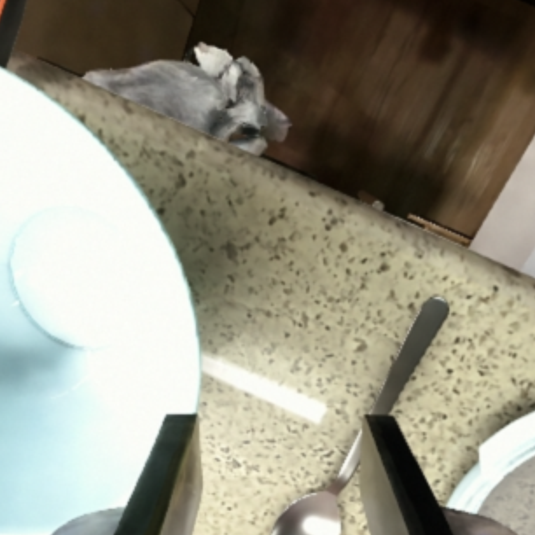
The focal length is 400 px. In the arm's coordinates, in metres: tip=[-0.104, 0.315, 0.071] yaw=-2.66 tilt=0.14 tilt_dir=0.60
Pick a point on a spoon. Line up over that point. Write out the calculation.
Spoon: at (319, 528)
Where the gripper would land: (304, 301)
Error right in the image ≈ 0.012 m
Error up in the image ≈ -0.142 m
Image right, in the arm's axes = (cos(yaw), sin(yaw)) = (cos(-2.66), sin(-2.66)) = (-0.886, -0.463)
Image up, in the arm's axes = (-sin(yaw), cos(yaw)) = (0.463, -0.886)
Move = error right · image right + error up · image up = 0.012 · (-0.886, -0.463) + (-0.142) · (0.463, -0.886) = (-0.076, 0.120) m
Goal = tip + move = (-0.104, 0.315) + (-0.076, 0.120) = (-0.180, 0.435) m
Length of the move = √((-0.076)² + 0.120²) = 0.142 m
Lined up before the move (within 0.02 m)? 0.142 ≥ 0.02, so no
